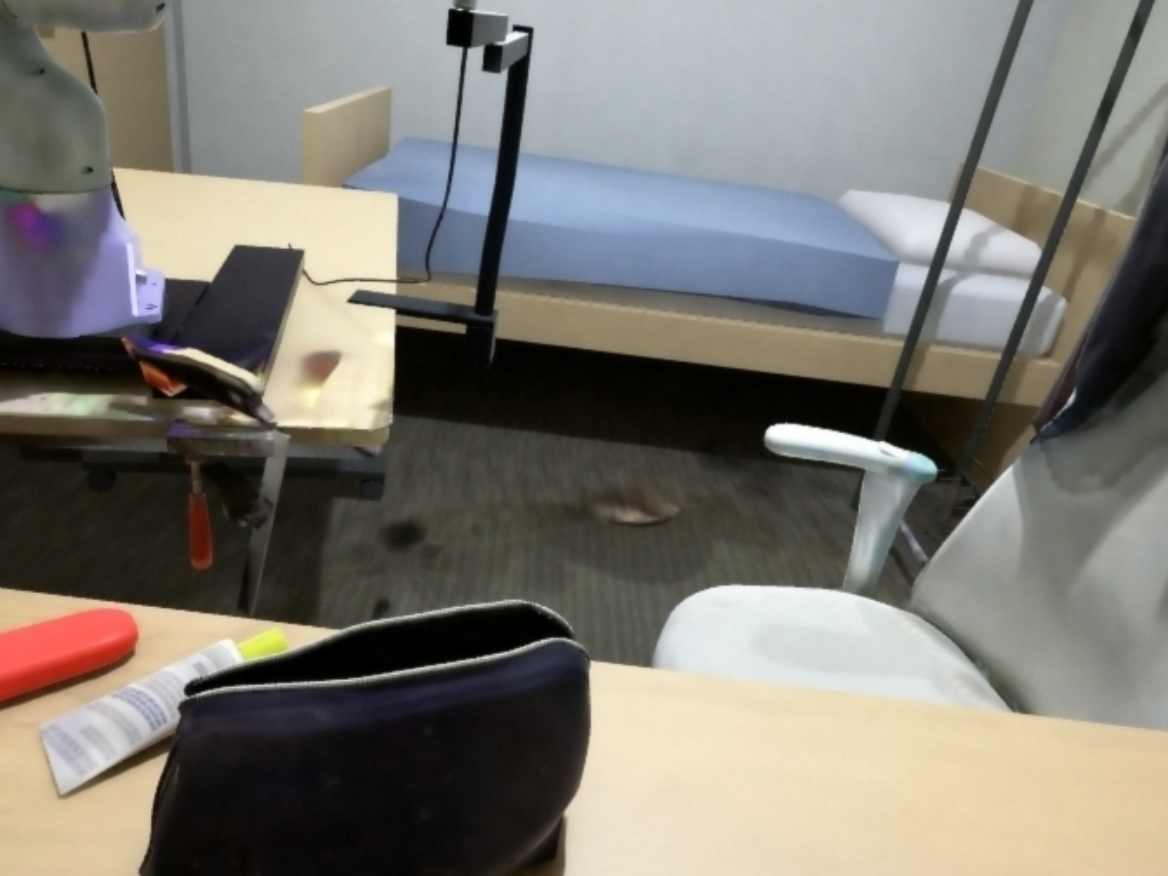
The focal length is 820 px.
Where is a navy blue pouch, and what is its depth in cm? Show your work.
Position in the image: (306, 734)
Opposite edges: (149, 836), (590, 705)
Apparent size = sqrt((590 - 149)^2 + (836 - 705)^2) = 460 px
Actual size ≈ 18.2 cm
Distance from the camera = focal length * actual size / apparent size = 820 * 18.2 / 460 = 32.4 cm
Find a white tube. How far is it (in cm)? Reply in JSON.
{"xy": [103, 743], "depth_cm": 41.5}
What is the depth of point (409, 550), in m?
1.912
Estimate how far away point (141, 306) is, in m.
0.896
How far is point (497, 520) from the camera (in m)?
2.070
